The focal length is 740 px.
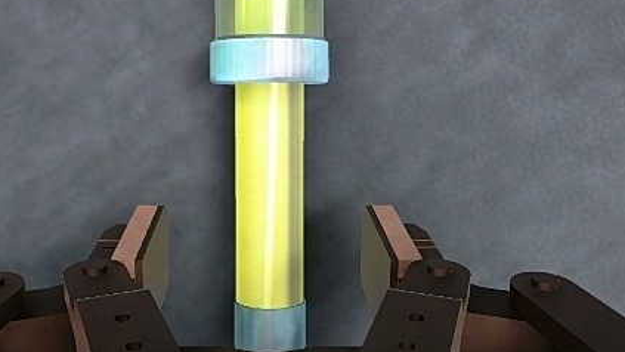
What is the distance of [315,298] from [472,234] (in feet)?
0.159

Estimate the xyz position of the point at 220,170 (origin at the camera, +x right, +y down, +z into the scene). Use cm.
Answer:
(-2.6, -0.2, 21.0)

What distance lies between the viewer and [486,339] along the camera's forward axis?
0.463 ft

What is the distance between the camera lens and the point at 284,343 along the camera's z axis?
191 mm

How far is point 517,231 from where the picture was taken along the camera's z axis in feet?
0.716

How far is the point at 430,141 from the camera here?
21.4 cm

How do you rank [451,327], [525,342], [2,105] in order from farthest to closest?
1. [2,105]
2. [525,342]
3. [451,327]

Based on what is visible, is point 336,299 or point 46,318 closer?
point 46,318

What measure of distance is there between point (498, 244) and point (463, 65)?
52 mm

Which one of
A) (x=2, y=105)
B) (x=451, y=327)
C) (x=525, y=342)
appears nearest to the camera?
(x=451, y=327)

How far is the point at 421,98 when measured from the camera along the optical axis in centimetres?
21.2

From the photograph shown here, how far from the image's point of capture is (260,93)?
0.606ft

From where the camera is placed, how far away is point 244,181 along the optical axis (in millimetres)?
189

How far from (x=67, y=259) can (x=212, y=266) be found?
42 millimetres

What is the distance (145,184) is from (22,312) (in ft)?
0.255

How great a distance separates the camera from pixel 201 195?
210 millimetres

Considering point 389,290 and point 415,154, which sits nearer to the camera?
point 389,290

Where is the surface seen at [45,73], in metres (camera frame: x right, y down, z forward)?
(-0.076, -0.029, 0.203)

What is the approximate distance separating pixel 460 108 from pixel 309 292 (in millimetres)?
68

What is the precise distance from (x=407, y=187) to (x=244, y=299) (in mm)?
58

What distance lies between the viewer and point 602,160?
0.218 meters

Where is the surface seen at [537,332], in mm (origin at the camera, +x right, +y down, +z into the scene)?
(40, 28, 138)

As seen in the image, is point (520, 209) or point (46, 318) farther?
point (520, 209)
